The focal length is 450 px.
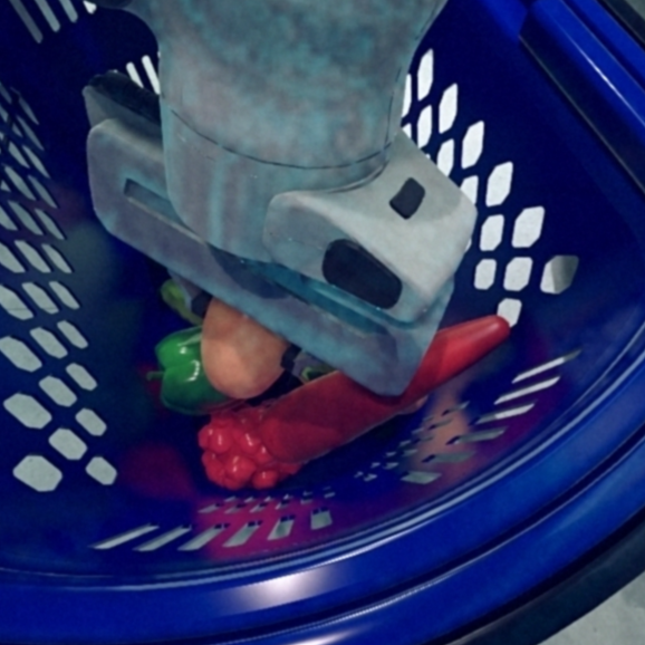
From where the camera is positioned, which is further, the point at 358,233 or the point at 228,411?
the point at 228,411

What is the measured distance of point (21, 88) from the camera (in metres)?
0.342

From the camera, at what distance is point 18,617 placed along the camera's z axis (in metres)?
0.106

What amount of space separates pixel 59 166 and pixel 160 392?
0.649 feet

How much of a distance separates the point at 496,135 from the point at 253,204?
147 millimetres

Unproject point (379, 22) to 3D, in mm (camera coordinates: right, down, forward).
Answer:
(14, -75, 115)

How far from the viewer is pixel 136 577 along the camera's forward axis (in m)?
0.118

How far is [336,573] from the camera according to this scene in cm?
11.0

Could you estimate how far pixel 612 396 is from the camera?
126mm

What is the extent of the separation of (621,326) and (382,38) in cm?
12.8

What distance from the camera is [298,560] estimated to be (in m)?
0.111

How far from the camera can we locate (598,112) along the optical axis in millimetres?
177

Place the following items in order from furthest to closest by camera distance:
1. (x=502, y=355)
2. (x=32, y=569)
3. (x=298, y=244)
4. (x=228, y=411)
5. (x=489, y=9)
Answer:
(x=228, y=411) > (x=502, y=355) > (x=489, y=9) > (x=298, y=244) > (x=32, y=569)

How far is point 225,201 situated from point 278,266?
0.048m

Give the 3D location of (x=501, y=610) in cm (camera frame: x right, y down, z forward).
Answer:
(4.3, 7.0, 10.9)

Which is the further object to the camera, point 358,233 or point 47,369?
point 47,369

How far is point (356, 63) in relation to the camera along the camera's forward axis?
125 mm
